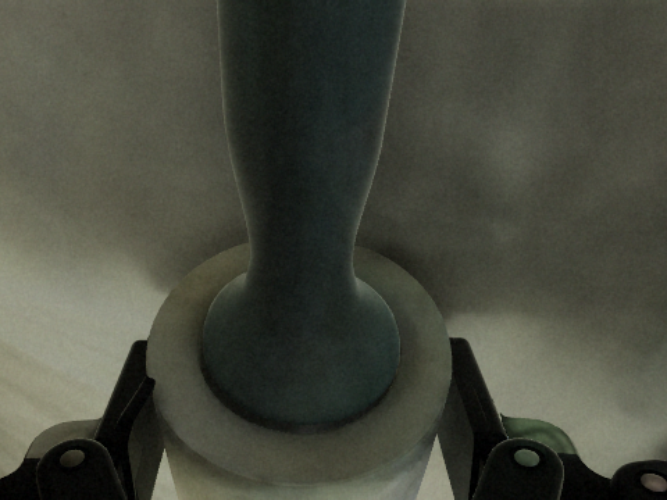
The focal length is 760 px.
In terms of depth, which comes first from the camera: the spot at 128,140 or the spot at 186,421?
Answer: spot at 186,421
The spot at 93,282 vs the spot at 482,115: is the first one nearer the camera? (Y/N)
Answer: N.
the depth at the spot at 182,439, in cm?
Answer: 13.8
